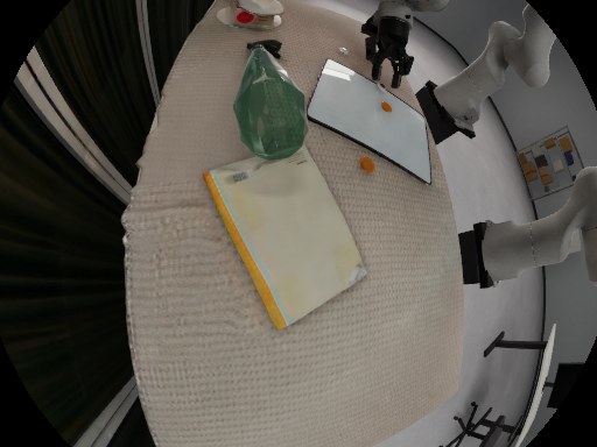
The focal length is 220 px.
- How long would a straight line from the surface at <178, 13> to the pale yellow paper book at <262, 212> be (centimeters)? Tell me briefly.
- Straight line: 96.8 cm.
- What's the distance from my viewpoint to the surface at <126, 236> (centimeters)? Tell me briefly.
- Roughly 21.1 cm.
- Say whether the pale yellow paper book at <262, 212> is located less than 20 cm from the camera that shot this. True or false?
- false
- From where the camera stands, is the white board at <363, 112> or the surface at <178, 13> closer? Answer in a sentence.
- The white board at <363, 112> sits closer.
